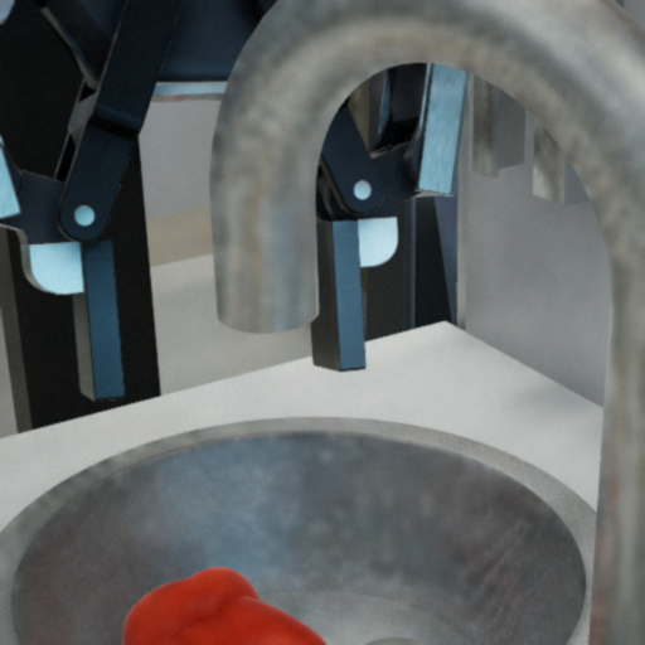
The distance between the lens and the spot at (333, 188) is 319 mm.
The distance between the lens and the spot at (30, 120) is 710 mm.
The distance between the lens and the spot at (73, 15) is 299 mm.
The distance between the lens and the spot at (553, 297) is 418 mm.
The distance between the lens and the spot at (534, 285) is 425 mm.
